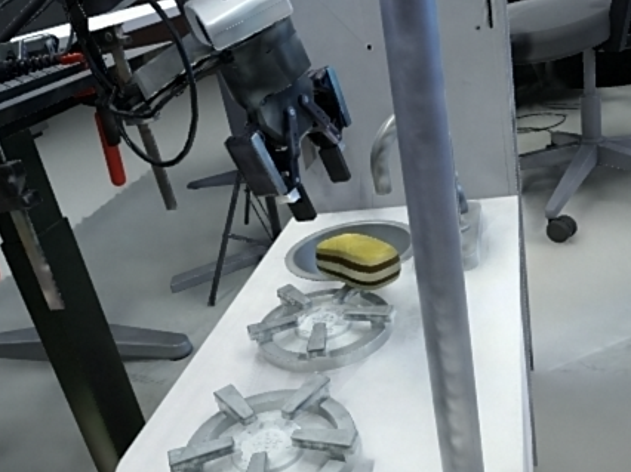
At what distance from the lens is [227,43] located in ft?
1.58

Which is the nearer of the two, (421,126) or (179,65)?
(421,126)

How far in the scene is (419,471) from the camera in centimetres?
44.6

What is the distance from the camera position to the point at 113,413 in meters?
0.91

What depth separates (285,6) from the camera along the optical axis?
48.1 cm

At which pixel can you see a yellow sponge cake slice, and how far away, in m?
[375,268], 0.619 m

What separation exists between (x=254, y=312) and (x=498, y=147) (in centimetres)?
37.2

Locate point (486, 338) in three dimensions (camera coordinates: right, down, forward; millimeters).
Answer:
(147, 88, 576)

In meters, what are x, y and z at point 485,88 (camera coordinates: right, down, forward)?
(0.201, -0.176, 0.810)

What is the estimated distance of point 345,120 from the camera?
2.109 ft

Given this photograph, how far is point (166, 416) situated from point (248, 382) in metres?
0.08

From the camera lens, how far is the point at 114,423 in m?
0.92

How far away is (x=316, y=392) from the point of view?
510 mm

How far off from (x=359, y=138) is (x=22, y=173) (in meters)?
0.42

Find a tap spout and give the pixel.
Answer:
(384,175)

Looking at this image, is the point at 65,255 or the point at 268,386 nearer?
the point at 268,386

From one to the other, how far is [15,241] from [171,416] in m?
0.37

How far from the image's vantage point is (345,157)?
2.920 feet

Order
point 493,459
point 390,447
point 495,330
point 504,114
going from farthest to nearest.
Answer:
1. point 504,114
2. point 495,330
3. point 390,447
4. point 493,459
